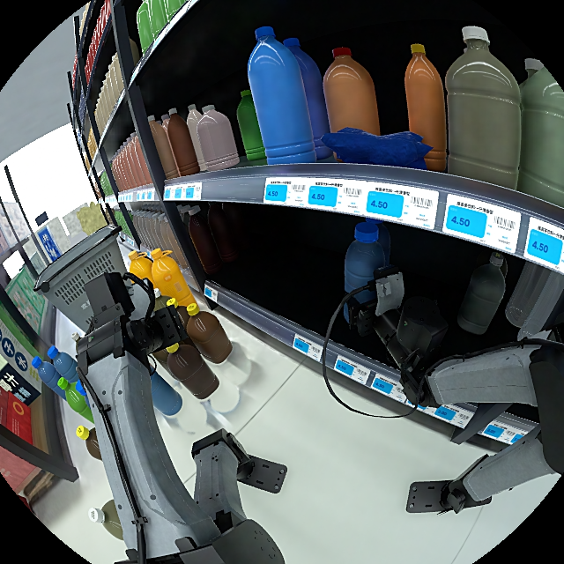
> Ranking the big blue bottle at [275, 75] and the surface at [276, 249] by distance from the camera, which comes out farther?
surface at [276, 249]
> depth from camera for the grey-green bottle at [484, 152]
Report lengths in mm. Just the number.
146
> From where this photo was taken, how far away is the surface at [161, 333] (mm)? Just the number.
351
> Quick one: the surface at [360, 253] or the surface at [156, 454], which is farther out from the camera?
surface at [360, 253]
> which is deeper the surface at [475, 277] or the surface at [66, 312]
surface at [66, 312]
